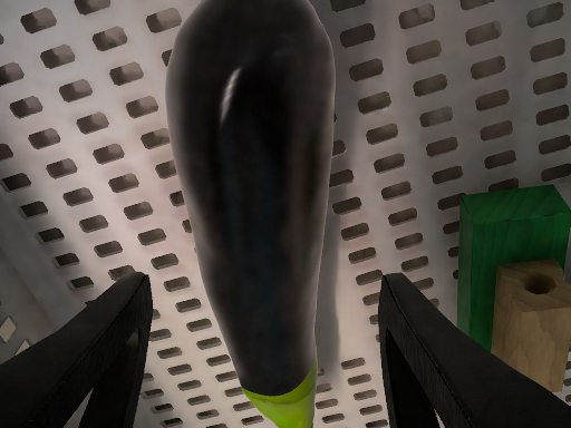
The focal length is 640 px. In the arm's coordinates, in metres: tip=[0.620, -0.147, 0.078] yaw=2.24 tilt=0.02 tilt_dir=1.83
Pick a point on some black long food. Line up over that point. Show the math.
Black long food: at (248, 75)
Where the gripper would land: (262, 255)
Gap right in the picture ≈ -0.003 m
Gap up in the picture ≈ 0.053 m
Picture right, in the arm's axes = (cos(yaw), sin(yaw)) = (cos(2.24), sin(2.24)) = (-0.620, 0.784)
Picture up, in the arm's axes = (-sin(yaw), cos(yaw)) = (-0.784, -0.620)
Move = gap right * picture right + gap up * picture up = -0.003 * (-0.620, 0.784) + 0.053 * (-0.784, -0.620) = (-0.040, -0.035) m
New position = tip + move = (0.620, -0.147) + (-0.040, -0.035) = (0.580, -0.182) m
Length of the move = sqrt((-0.040)^2 + (-0.035)^2) = 0.053 m
Lined up before the move (within 0.02 m)? 0.053 >= 0.02, so no
